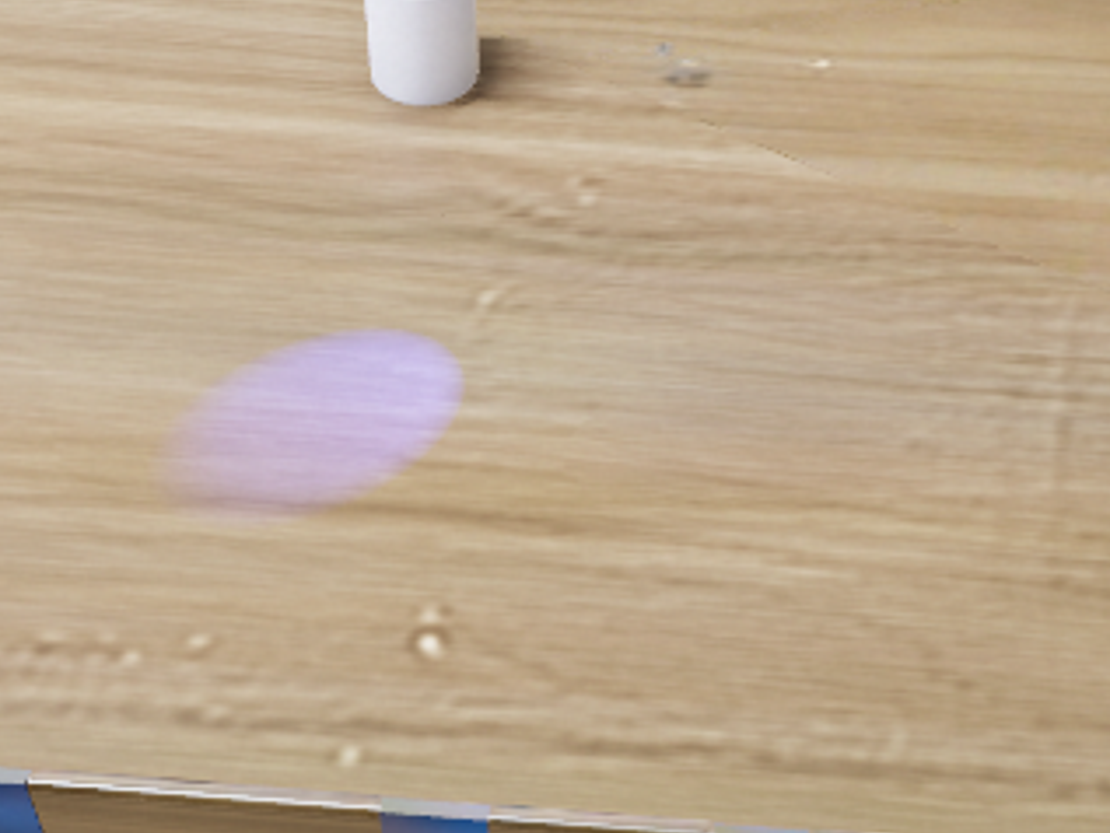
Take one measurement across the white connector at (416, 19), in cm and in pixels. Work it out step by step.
Physical size ≈ 3.2 cm
Opposite edges: (368, 21), (475, 17)
Size in the image = √((475 - 368)² + (21 - 17)²) = 107 px
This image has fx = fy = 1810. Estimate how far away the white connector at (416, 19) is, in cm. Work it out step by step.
Distance = focal length · physical size / size in the image = 1810 · 3.2 / 107 = 54.1 cm
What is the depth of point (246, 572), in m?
0.43
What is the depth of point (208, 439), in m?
0.46
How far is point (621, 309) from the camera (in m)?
0.50
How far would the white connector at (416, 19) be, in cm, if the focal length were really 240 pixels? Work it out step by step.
Distance = focal length · physical size / size in the image = 240 · 3.2 / 107 = 7.2 cm
